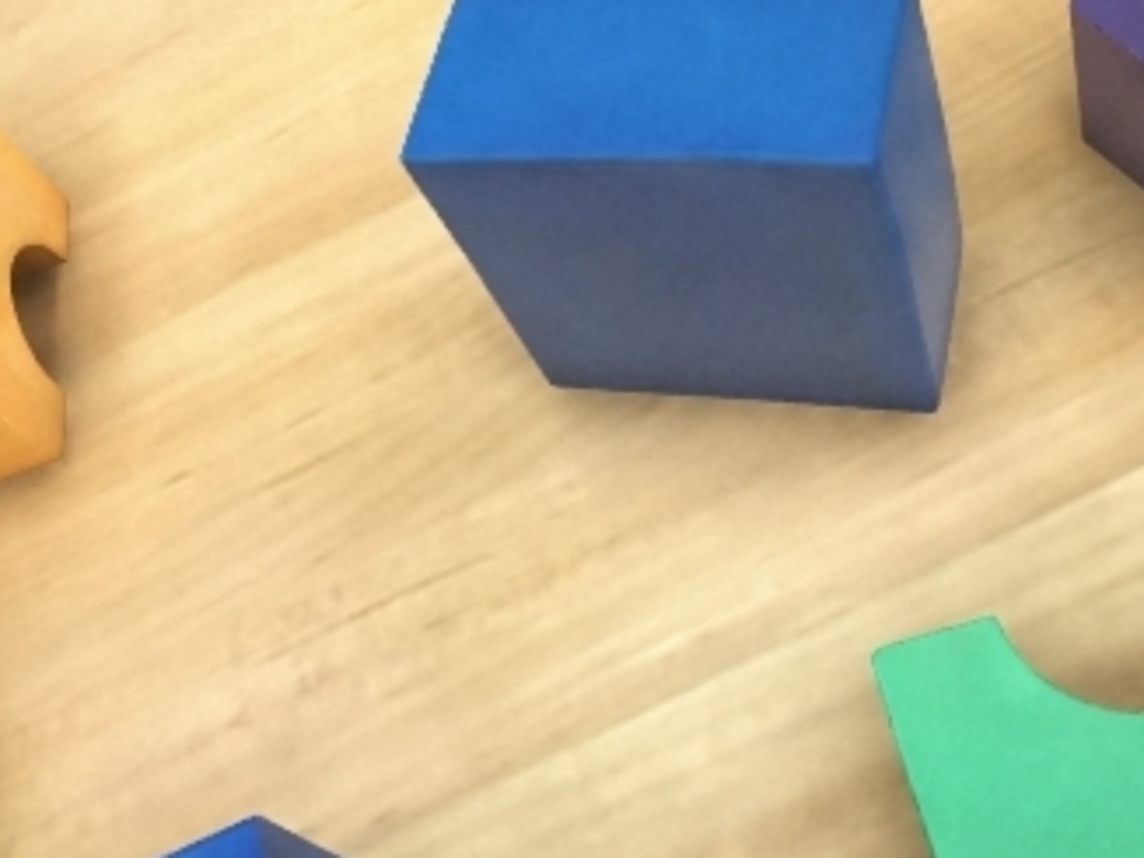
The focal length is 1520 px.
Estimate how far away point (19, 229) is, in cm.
34.3
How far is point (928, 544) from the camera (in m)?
0.257
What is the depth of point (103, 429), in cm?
33.0
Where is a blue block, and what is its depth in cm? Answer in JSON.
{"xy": [645, 159], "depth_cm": 22.0}
